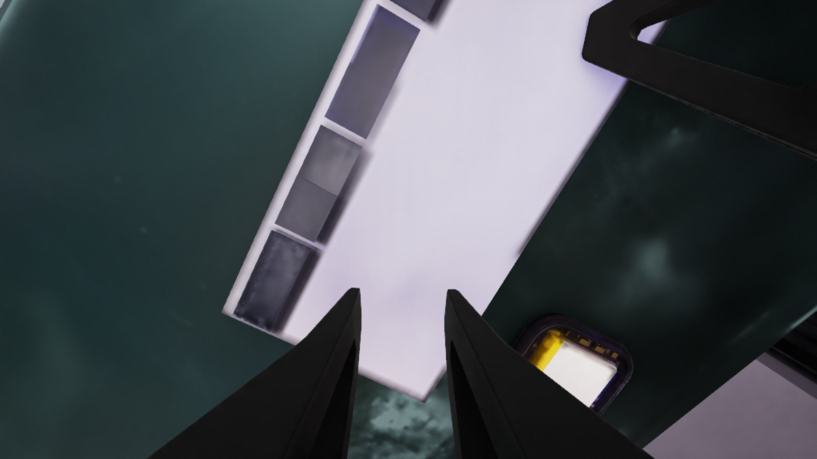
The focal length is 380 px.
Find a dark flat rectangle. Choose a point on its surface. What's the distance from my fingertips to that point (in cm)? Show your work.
Where the fingertips would meet: pixel (403, 304), depth ≈ 11.6 cm
Dark flat rectangle: pixel (382, 56), depth ≈ 12.9 cm
Forward = object depth - fingertip depth = 12.9 - 11.6 = 1.3 cm
Right of the fingertips ≈ -0.7 cm
Down from the fingertips ≈ -8.1 cm
Total distance = √(forward² + right² + down²) = √(1.3² + (-0.7)² + (-8.1)²) = 8.2 cm
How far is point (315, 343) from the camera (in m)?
0.077
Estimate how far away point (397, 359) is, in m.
0.160
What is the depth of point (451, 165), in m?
0.140
